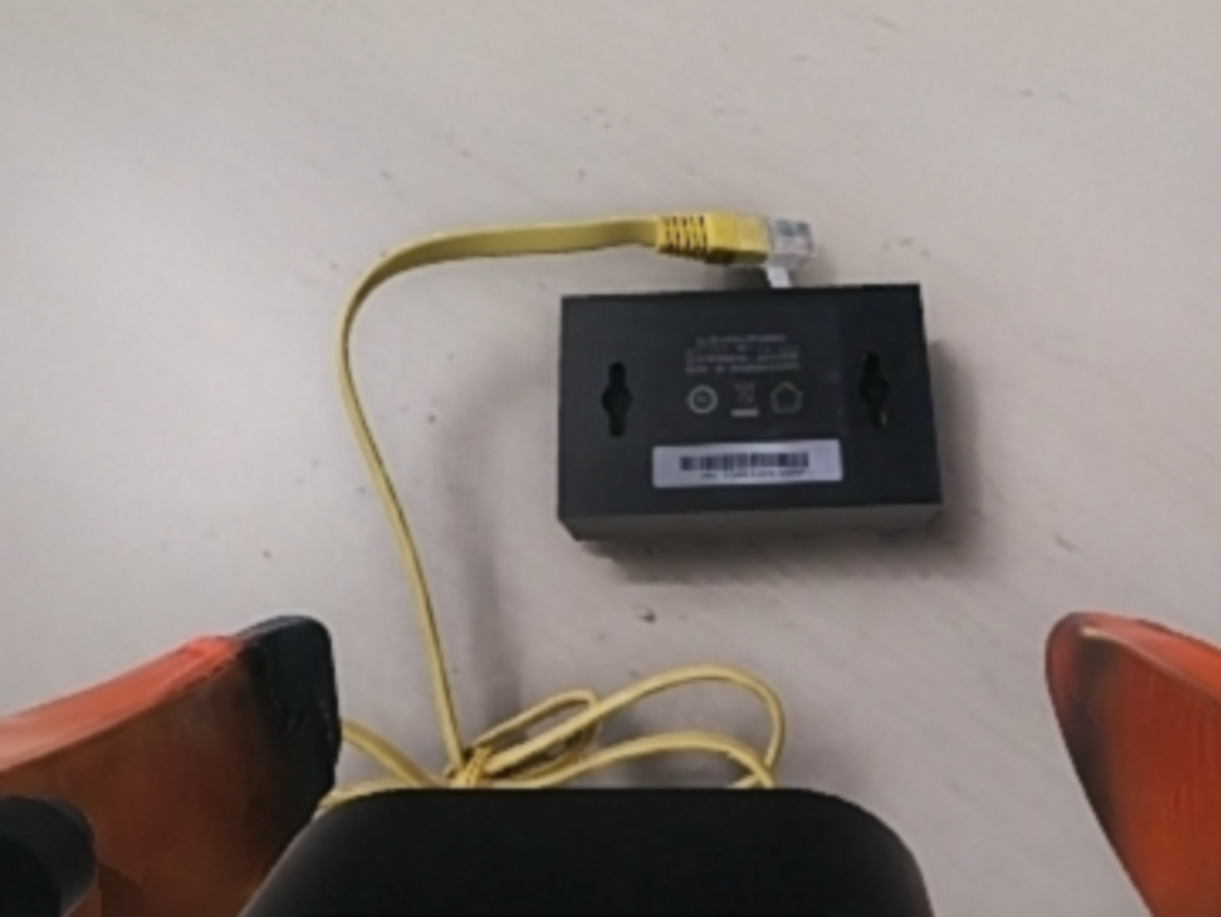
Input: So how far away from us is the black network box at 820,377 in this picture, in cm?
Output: 20.0 cm
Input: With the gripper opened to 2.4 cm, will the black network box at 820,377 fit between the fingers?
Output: nope
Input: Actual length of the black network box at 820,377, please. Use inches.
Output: 3.2 in
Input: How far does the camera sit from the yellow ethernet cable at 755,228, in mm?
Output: 220 mm
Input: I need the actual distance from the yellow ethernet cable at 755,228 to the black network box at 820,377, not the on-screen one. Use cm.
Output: 4.6 cm
